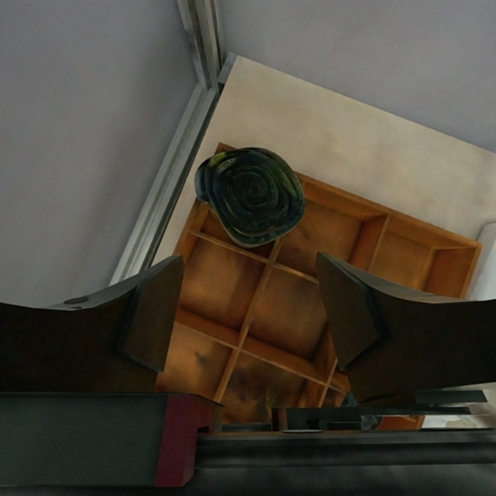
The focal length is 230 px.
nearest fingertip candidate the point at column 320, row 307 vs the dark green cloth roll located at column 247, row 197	The dark green cloth roll located at column 247, row 197
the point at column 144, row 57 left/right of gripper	Left
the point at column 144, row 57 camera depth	21.7cm
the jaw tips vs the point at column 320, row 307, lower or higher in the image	Higher
